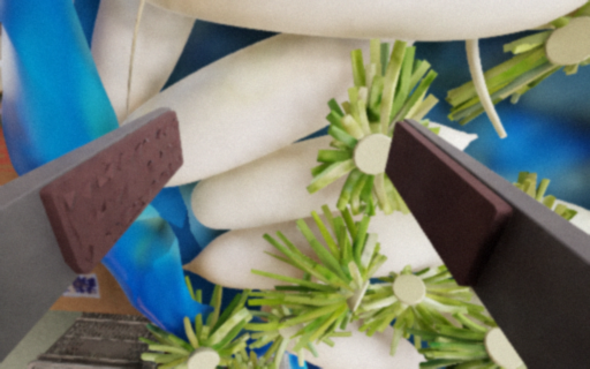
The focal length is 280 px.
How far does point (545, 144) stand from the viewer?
228 millimetres

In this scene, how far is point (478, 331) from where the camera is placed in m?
0.181

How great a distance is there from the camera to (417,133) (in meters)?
0.082

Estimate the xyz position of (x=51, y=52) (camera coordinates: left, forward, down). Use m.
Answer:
(0.098, 0.112, -0.053)

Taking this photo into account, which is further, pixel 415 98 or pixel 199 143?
pixel 199 143

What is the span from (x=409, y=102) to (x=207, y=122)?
0.112 meters

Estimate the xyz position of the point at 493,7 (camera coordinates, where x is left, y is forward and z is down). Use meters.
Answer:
(-0.088, 0.123, -0.079)

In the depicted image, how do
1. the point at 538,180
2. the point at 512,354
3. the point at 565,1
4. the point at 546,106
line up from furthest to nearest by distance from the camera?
the point at 538,180, the point at 546,106, the point at 512,354, the point at 565,1

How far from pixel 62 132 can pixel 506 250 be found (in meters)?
0.170

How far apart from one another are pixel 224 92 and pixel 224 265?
0.434 feet

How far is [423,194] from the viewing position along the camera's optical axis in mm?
72

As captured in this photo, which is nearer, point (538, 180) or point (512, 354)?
point (512, 354)

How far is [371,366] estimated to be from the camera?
234mm

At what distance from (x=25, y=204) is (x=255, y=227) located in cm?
18.6

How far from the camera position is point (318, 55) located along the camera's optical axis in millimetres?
157

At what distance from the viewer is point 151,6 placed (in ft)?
0.535

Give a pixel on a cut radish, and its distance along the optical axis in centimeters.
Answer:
(370, 105), 13.4 centimeters

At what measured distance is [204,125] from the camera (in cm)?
16.6
